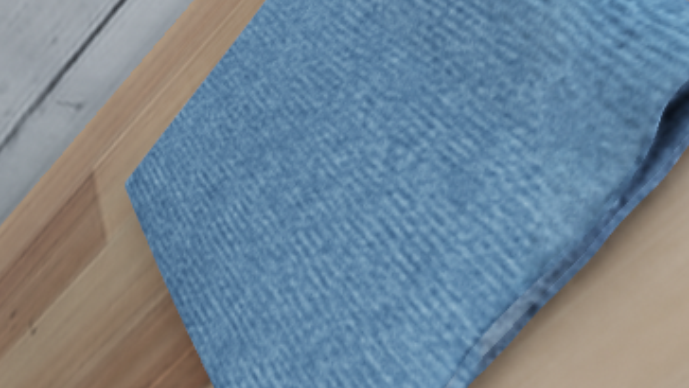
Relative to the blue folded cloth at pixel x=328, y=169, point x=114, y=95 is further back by 8 centimeters.
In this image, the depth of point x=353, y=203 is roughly 15 centimeters.
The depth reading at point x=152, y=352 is 18 centimeters.
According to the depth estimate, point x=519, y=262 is 12 centimeters from the camera.
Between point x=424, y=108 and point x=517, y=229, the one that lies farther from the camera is point x=424, y=108.
